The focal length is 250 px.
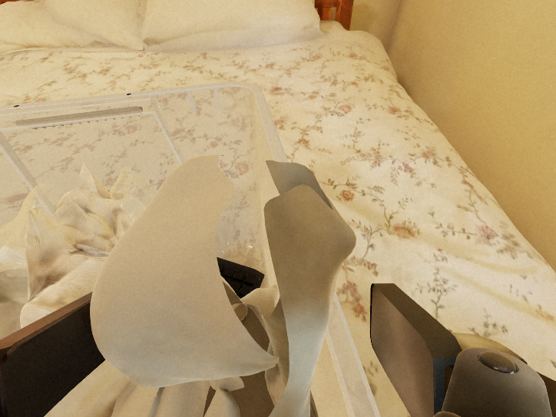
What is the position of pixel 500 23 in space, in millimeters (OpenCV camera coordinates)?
(601, -499, 634)

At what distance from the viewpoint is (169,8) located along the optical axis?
2.901ft

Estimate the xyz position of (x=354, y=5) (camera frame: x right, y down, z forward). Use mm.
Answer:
(410, -1079, 1280)

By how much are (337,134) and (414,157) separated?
16.4 cm

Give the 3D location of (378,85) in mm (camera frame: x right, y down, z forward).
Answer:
(280, -341, 674)

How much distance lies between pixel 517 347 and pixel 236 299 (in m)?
0.326

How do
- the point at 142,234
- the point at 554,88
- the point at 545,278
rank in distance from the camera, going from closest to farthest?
1. the point at 142,234
2. the point at 545,278
3. the point at 554,88

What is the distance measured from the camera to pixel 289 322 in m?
0.064

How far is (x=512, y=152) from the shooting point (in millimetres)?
606

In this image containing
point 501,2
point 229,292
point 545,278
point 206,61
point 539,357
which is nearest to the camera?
point 229,292

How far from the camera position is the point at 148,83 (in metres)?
0.791

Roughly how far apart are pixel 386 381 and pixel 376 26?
66.07 inches

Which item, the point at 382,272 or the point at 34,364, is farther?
the point at 382,272

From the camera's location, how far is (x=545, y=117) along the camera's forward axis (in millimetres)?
521

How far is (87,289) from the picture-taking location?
0.182 meters

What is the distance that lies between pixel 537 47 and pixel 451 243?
22.25 inches

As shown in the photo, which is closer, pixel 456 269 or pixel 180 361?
pixel 180 361

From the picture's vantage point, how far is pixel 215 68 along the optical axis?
0.829m

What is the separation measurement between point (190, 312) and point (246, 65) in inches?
37.04

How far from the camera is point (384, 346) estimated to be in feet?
0.251

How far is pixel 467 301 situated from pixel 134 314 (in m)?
0.377

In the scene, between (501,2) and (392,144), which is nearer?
(392,144)

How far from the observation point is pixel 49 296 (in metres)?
0.161
